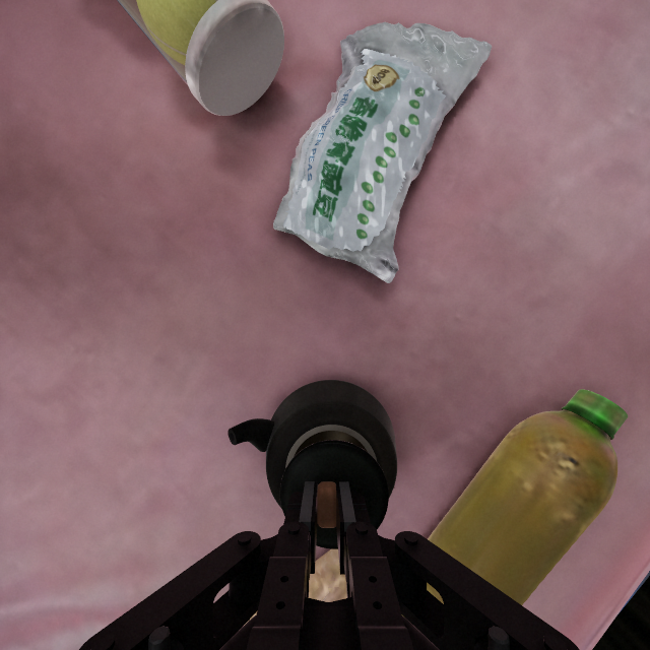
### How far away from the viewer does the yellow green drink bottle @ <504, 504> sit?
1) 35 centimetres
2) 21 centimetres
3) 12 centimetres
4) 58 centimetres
2

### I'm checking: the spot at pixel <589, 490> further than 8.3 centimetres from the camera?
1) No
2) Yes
2

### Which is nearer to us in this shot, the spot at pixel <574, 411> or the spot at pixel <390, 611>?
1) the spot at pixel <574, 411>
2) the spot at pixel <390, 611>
2

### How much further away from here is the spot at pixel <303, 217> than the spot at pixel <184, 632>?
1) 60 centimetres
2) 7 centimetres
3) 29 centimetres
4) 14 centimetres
4

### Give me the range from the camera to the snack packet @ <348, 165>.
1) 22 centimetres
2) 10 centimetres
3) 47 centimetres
1

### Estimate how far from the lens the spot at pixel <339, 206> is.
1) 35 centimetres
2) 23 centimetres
2

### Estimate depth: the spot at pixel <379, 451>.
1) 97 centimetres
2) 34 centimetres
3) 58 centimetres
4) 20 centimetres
4

